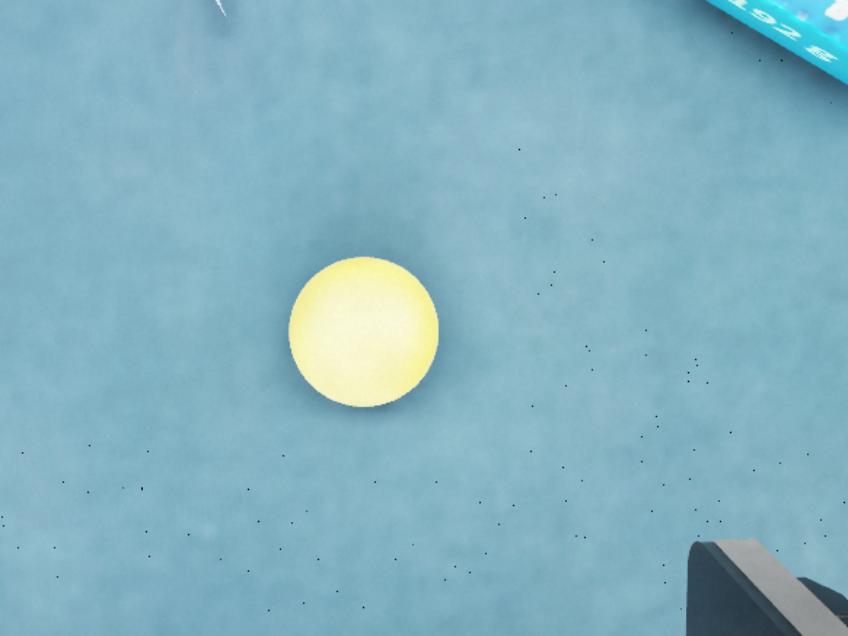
Query: Give the horizontal offset in the image from the fingertips to the yellow ball at (348, 321).
Result: Right: 0.5 inches
Query: Give the horizontal offset in the image from the fingertips to the spot at pixel (252, 274).
Result: Left: 0.8 inches
Query: Give the horizontal offset in the image from the fingertips to the spot at pixel (195, 407).
Result: Left: 1.6 inches
